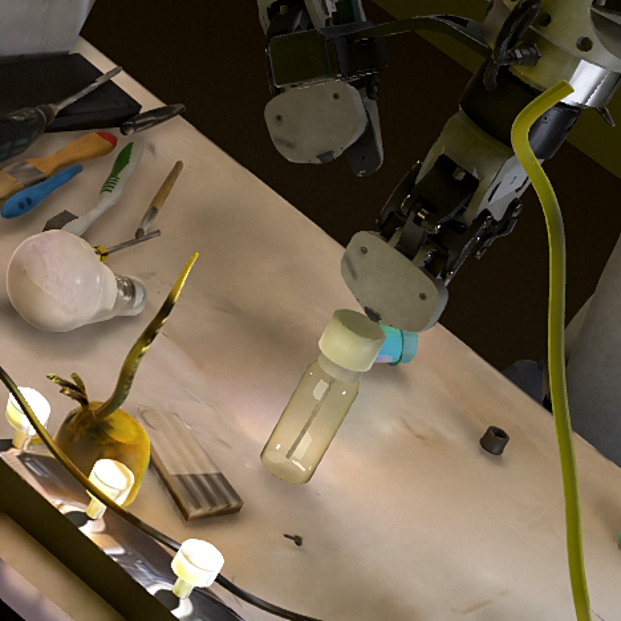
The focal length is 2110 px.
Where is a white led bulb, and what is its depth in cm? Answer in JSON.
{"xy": [69, 297], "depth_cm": 115.9}
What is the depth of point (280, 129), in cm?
124.9
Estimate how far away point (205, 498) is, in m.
1.091
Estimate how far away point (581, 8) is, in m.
1.017
